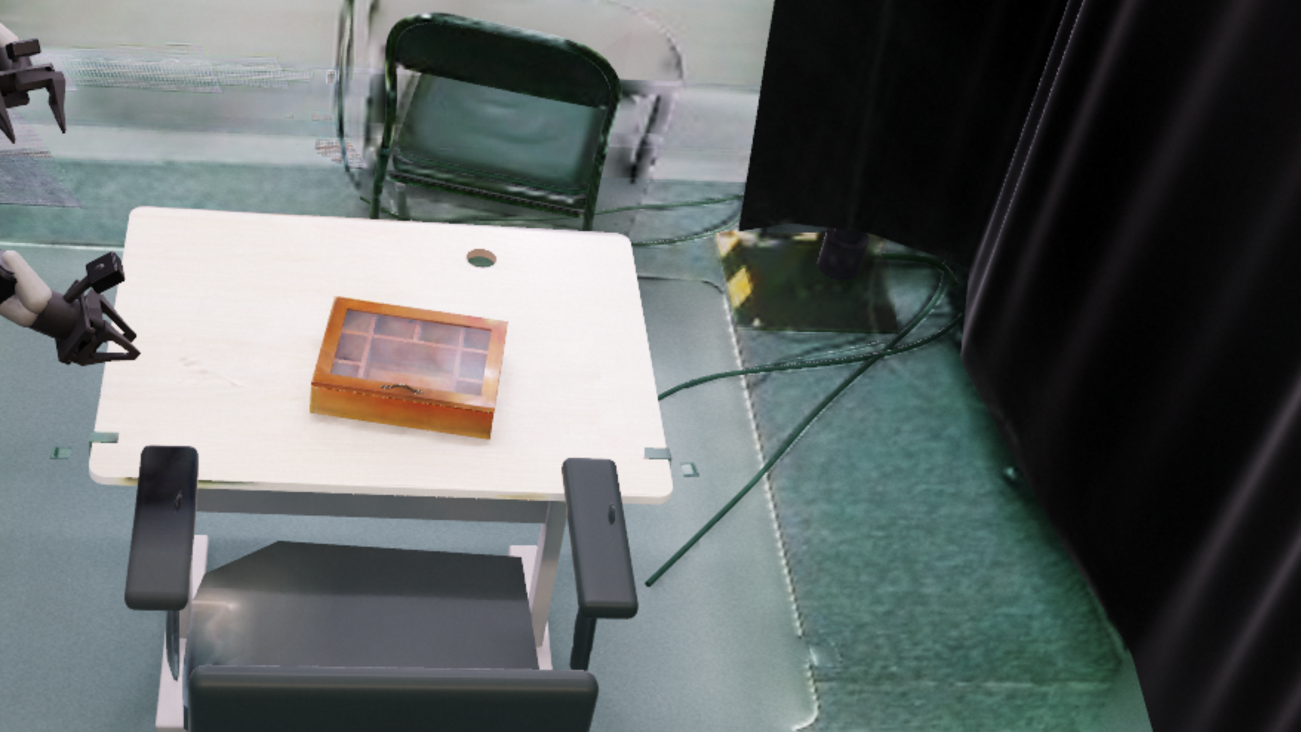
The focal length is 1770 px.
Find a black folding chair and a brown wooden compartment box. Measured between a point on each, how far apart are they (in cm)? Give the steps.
Black folding chair: pixel (492, 89), depth ≈ 359.3 cm
Brown wooden compartment box: pixel (393, 362), depth ≈ 252.2 cm
Difference across the image ≈ 60.1 cm
Depth difference = 359.3 − 252.2 = 107.1 cm
Distance = √(difference across the image² + depth difference²) = √(60.1² + 107.1²) = 122.8 cm
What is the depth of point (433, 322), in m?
2.595
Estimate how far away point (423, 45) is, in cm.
321.4
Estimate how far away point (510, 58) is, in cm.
319.8
